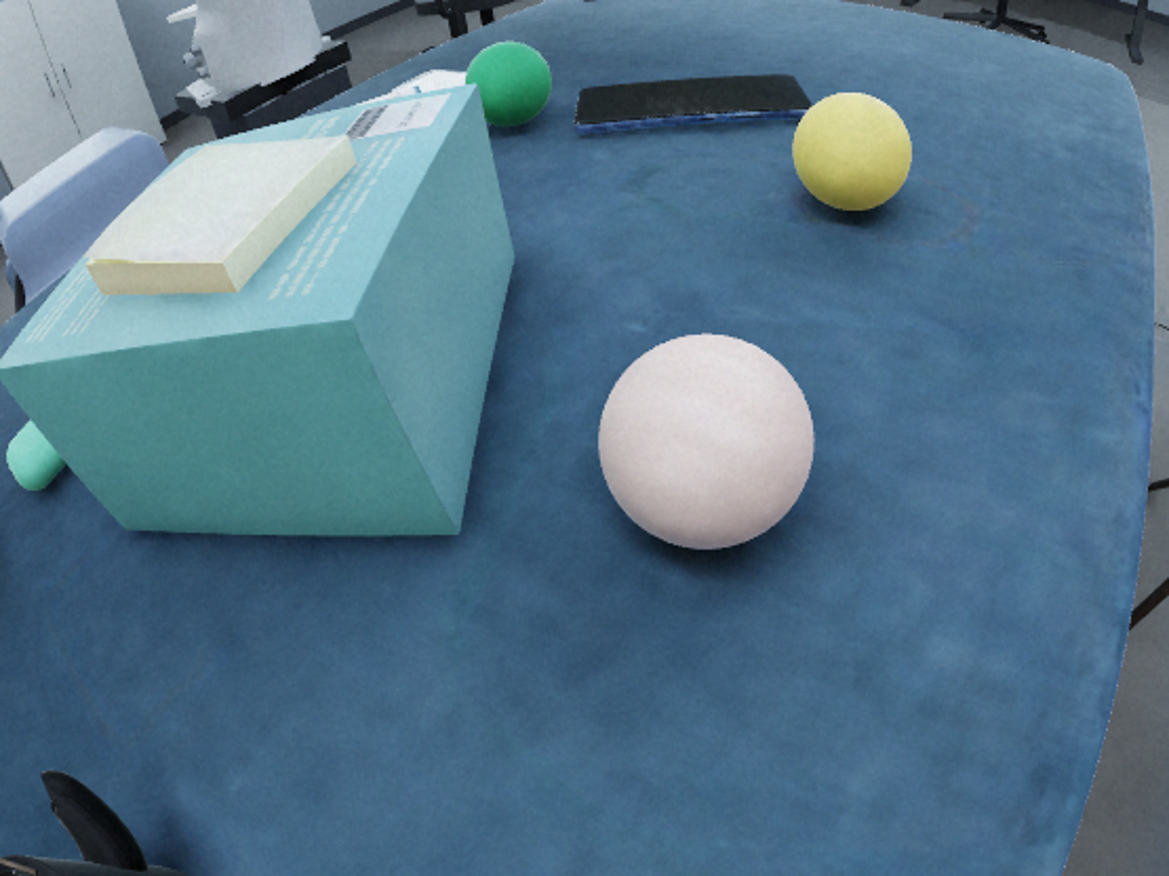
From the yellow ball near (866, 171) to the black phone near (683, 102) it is 0.19 metres.
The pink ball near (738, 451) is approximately 0.06 metres in width.
